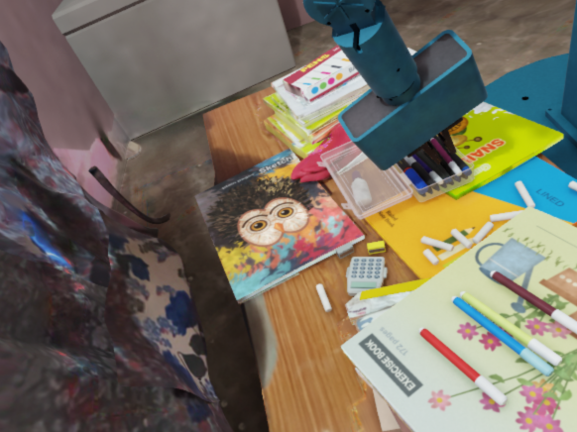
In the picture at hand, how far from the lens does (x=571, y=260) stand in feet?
1.377

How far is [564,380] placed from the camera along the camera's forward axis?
351mm

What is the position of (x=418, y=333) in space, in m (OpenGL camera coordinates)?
(0.116, -0.105, -0.410)

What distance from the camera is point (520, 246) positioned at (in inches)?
17.50

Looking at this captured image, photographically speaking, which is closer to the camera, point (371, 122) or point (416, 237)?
point (371, 122)

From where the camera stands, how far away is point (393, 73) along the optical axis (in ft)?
1.388

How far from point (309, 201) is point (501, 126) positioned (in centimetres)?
30.1

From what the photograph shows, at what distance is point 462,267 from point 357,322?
13.0 centimetres

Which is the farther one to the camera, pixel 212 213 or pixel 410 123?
pixel 212 213

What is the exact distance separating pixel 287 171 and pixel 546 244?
42.4 centimetres

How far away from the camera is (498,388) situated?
360mm

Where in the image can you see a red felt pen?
[500,398]

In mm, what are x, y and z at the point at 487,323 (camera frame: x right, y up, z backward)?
(168, -91, -392)

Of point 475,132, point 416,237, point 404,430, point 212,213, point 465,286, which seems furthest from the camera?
point 212,213

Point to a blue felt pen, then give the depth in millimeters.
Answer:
(538, 364), 356 millimeters

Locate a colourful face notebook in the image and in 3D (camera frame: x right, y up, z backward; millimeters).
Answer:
(273, 206), at (-24, 15, -716)

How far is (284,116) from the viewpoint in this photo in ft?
2.723

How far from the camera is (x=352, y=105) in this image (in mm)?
503

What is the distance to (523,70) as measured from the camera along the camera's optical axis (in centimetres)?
104.4

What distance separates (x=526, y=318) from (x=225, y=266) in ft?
1.287
